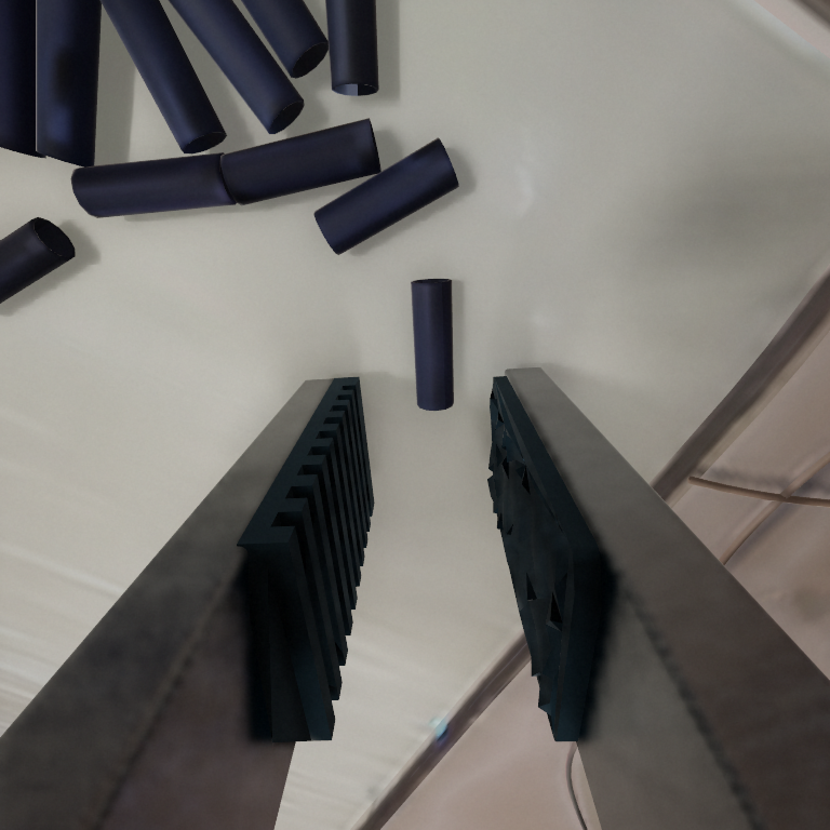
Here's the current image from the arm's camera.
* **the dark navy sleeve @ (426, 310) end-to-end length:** 2.1 centimeters
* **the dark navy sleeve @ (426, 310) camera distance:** 6.6 centimeters
